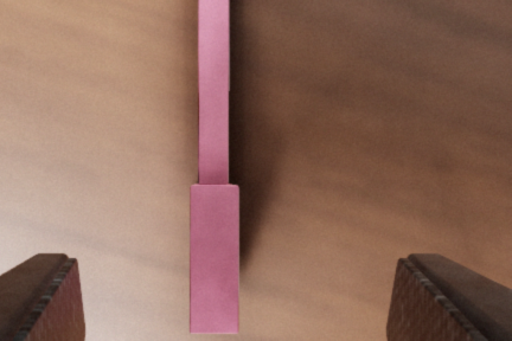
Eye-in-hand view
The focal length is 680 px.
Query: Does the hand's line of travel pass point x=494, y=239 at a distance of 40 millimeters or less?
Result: No
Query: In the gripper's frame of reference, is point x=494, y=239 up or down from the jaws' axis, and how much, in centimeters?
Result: 2.3 centimeters down
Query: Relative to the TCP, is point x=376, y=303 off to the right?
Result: Yes
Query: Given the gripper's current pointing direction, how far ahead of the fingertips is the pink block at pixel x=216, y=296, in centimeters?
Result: Around 1.2 centimeters
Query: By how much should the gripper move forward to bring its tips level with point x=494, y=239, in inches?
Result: Around 1.8 inches
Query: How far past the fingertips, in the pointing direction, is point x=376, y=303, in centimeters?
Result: Around 3.9 centimeters
